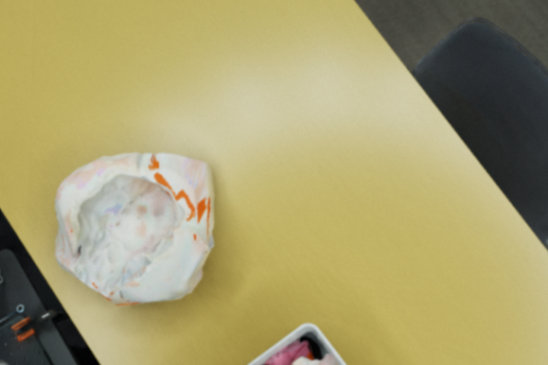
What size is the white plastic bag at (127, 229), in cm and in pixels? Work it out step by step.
True size ~ 33.5 cm
Endpoints: (57, 229), (212, 229)
Size in the image = 212 - 57 = 155 px
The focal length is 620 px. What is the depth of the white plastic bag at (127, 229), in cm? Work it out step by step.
Distance from the camera = focal length * true size / size in the image = 620 * 33.5 / 155 = 134.0 cm
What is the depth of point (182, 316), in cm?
131.4
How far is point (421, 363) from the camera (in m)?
1.280
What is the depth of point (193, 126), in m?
1.365
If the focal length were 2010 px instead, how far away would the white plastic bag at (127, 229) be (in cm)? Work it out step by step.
Distance from the camera = focal length * true size / size in the image = 2010 * 33.5 / 155 = 434.4 cm
